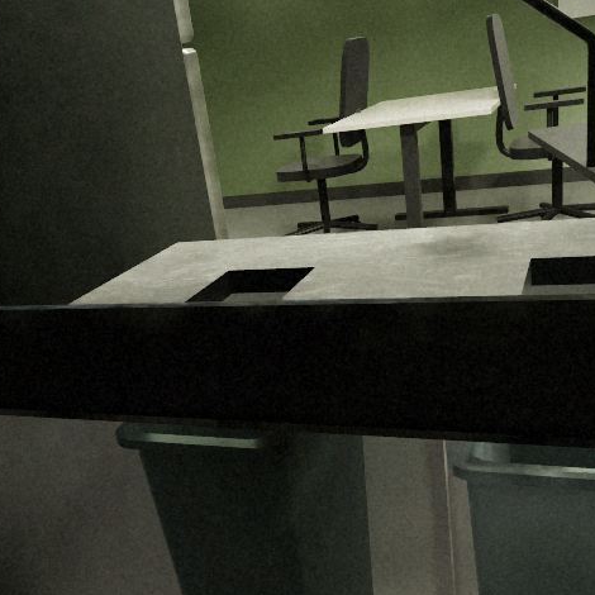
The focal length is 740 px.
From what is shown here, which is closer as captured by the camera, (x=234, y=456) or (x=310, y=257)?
(x=234, y=456)

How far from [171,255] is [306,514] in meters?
0.482

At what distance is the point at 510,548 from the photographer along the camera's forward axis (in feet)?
2.349

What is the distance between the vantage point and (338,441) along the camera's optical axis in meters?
1.005

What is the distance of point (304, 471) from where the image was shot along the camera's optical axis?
0.879 metres

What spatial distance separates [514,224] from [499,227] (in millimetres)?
21

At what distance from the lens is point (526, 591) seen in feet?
2.390

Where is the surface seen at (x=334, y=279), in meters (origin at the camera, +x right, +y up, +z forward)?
(0.045, 0.022, 0.917)

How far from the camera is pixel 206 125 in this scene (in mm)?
1450

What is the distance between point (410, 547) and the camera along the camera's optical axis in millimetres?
1264

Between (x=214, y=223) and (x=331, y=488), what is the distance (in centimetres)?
67.7

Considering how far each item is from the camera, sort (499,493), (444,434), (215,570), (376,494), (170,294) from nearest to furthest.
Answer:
(444,434)
(499,493)
(215,570)
(170,294)
(376,494)

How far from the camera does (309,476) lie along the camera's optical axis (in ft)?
2.940

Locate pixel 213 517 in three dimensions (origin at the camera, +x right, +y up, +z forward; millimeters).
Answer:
(-100, -260, 857)

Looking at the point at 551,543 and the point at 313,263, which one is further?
the point at 313,263

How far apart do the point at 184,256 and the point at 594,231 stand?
1.901ft

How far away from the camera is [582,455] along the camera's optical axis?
1028mm
